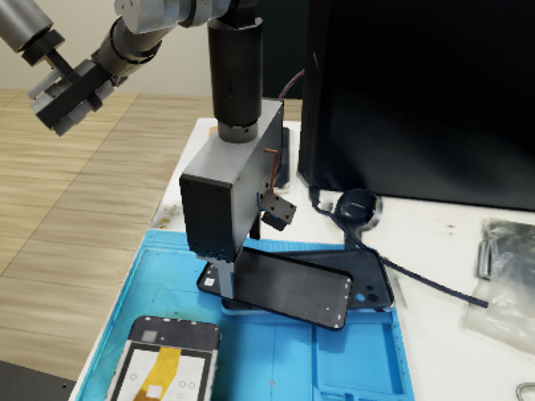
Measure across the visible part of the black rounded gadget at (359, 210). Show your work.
Physical span: about 5.0 cm
Edges: (342, 195), (370, 219)
Apparent span = sqrt((370 - 342)^2 + (219 - 195)^2) = 37 px
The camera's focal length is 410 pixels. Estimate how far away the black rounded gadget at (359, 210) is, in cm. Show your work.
Distance = focal length * physical span / apparent span = 410 * 5.0 / 37 = 55.4 cm
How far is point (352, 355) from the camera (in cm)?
40.5
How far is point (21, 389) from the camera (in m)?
0.853
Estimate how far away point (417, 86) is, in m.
0.489
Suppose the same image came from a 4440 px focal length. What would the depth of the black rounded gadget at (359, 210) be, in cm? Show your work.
Distance = focal length * physical span / apparent span = 4440 * 5.0 / 37 = 600.0 cm
